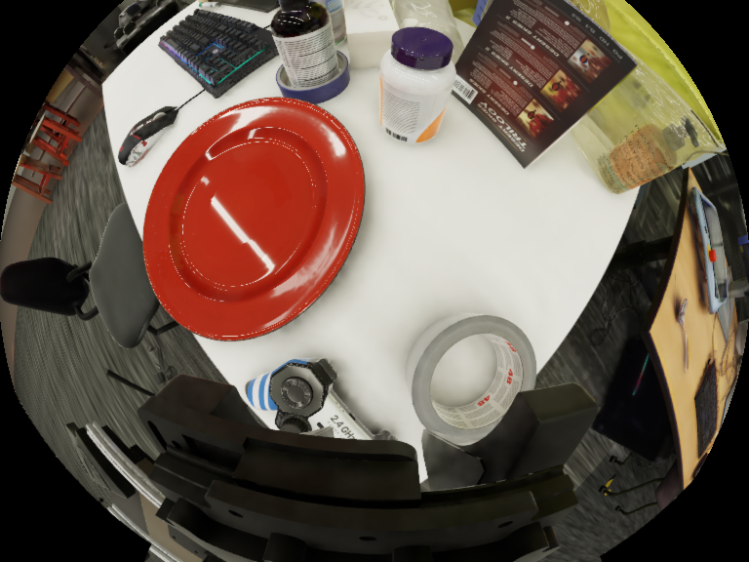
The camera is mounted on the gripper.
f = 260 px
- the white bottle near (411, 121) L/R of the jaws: Right.
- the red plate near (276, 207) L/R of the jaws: Left.
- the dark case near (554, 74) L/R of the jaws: Right.
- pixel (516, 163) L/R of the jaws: Right.
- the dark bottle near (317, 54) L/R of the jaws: Left.
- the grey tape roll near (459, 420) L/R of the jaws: Right.
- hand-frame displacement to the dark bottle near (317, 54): Left: 6.3 cm, up: 29.2 cm and forward: 12.7 cm.
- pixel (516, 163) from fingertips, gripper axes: Right: 14.8 cm, up: 18.7 cm and forward: 15.9 cm.
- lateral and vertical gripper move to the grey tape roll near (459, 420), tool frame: Right: 6.7 cm and down: 3.2 cm.
